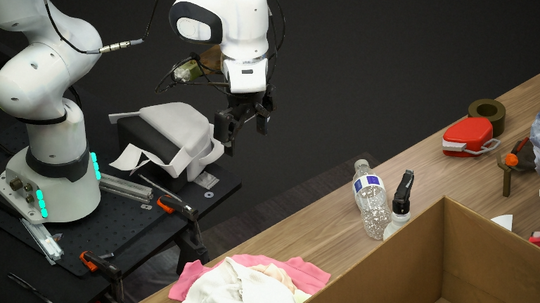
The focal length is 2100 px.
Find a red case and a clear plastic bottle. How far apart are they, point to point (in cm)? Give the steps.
Red case: pixel (481, 113), depth ~ 449.0 cm
Clear plastic bottle: pixel (375, 193), depth ~ 423.5 cm
Gap in the image plane ~ 29.1 cm
Depth gap = 449.0 - 423.5 = 25.5 cm
Straight-line distance = sqrt(gap in the image plane**2 + depth gap**2) = sqrt(29.1**2 + 25.5**2) = 38.7 cm
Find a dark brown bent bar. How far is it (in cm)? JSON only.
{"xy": [507, 180], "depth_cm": 428.0}
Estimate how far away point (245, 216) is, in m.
5.34
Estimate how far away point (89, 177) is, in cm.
415.7
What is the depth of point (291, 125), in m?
5.62
